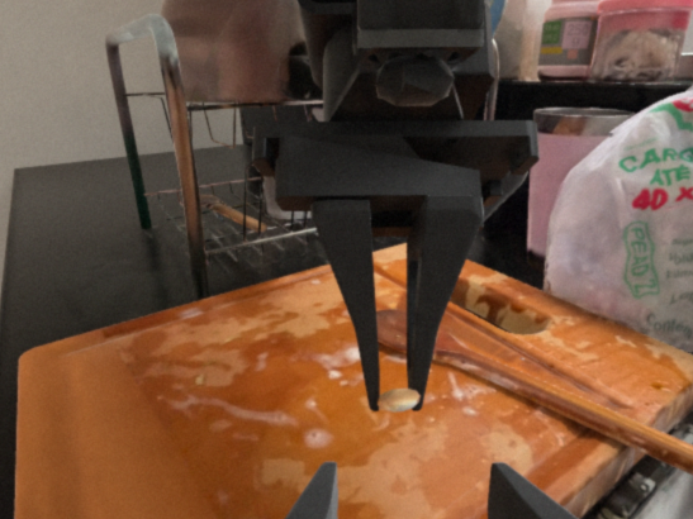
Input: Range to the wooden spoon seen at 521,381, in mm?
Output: 259 millimeters
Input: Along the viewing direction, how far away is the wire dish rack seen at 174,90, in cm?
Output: 35.2 centimeters
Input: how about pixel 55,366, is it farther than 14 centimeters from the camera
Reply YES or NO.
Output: YES
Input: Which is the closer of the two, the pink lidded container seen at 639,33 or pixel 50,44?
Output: the pink lidded container seen at 639,33
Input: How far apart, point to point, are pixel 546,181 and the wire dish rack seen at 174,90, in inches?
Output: 14.2 inches
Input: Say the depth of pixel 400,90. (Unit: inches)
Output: 3.6 inches
